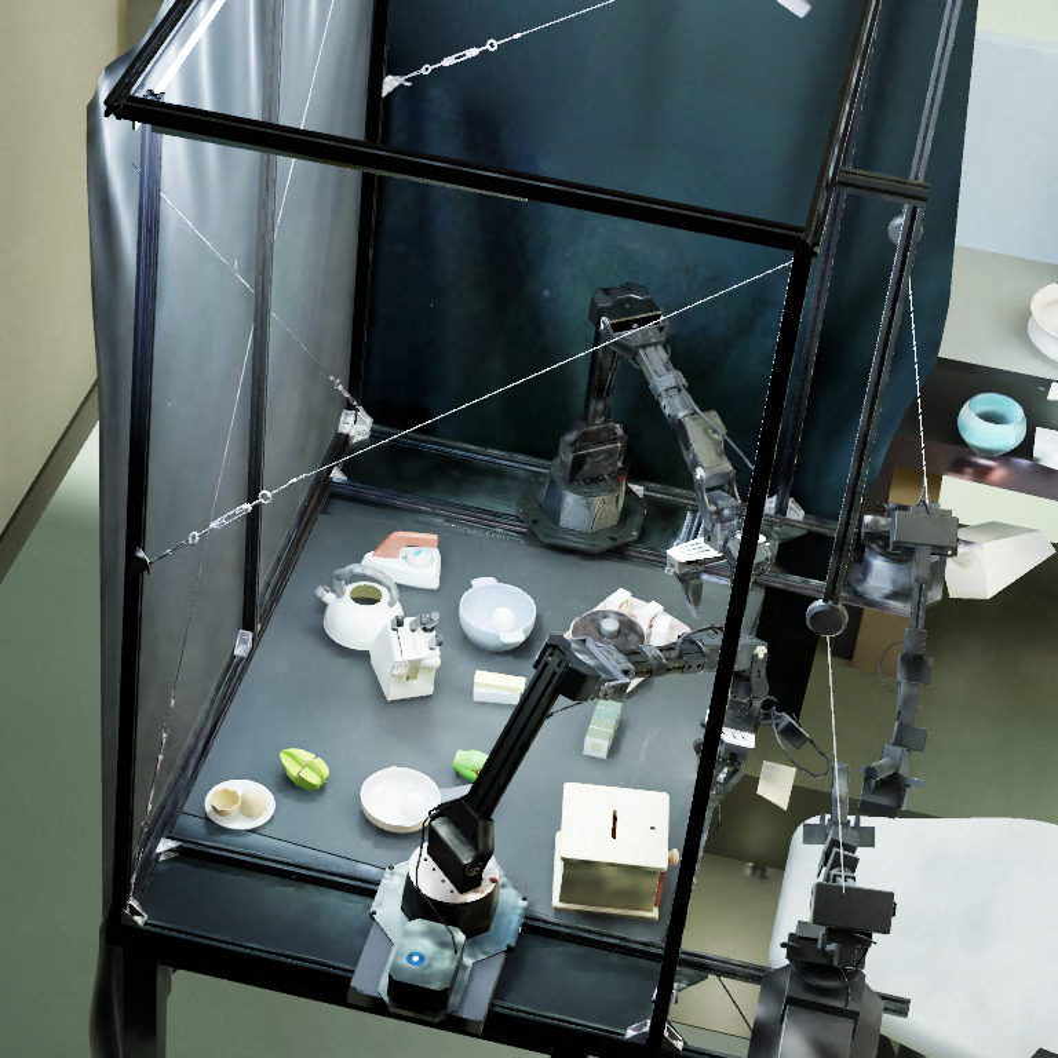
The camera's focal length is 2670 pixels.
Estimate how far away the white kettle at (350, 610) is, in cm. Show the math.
True size ≈ 14.1 cm
Edge pixels: (328, 638), (384, 572)
Apparent size = √((384 - 328)² + (638 - 572)²) = 87 px
Distance from the camera = focal length × true size / apparent size = 2670 × 14.1 / 87 = 432.7 cm
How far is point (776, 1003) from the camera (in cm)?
361.3
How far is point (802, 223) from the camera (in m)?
4.16
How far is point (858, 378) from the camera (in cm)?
436.0
